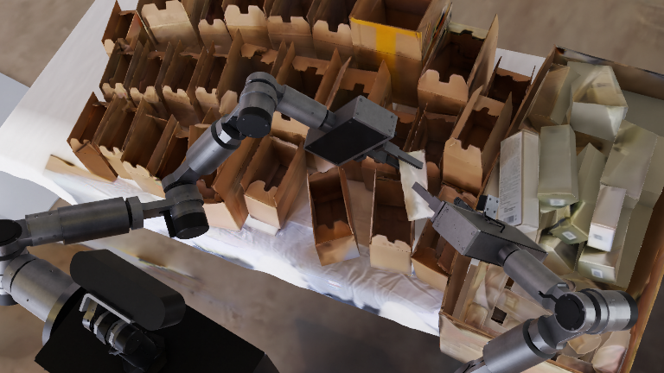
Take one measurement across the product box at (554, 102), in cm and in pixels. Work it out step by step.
Real span ~ 7.6 cm
Endpoints: (536, 93), (567, 109)
Span in pixels = sqrt((567 - 536)**2 + (109 - 93)**2) = 35 px
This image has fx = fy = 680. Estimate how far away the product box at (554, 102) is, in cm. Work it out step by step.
Depth = focal length * real span / span in pixels = 680 * 7.6 / 35 = 147.7 cm
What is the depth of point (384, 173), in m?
1.614
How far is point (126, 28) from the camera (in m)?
2.123
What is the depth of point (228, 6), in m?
1.845
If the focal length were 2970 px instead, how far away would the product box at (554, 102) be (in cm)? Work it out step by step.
Depth = focal length * real span / span in pixels = 2970 * 7.6 / 35 = 644.9 cm
